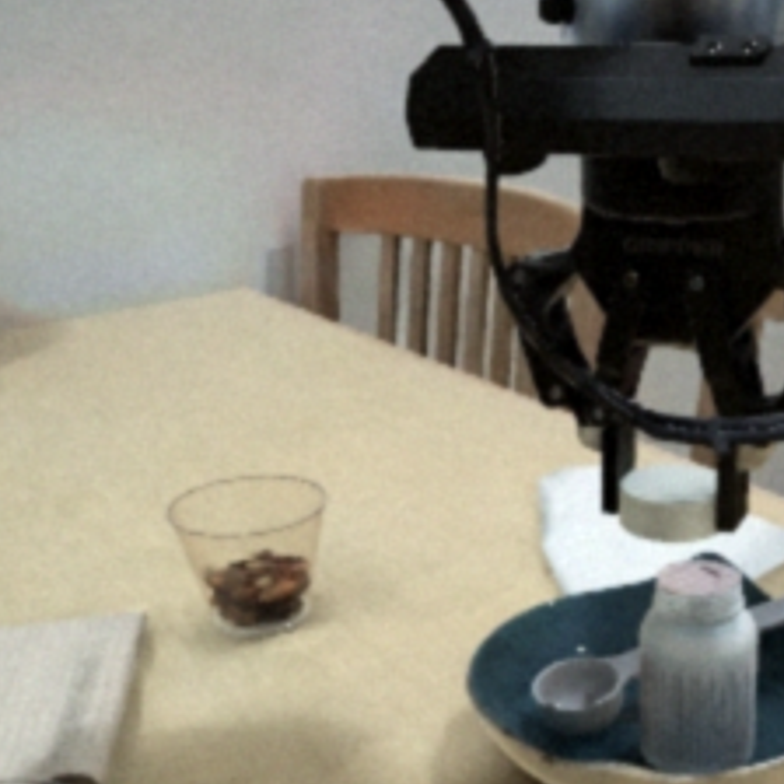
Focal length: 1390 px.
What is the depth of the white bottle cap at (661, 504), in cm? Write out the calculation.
Actual span: about 3.7 cm
Endpoints: (619, 504), (714, 504)
Span in pixels = 714 - 619 = 95 px
Distance from the camera = focal length * actual span / span in pixels = 1390 * 3.7 / 95 = 54.1 cm
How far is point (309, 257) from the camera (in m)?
1.606
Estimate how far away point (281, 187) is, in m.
1.643
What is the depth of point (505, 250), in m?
1.420
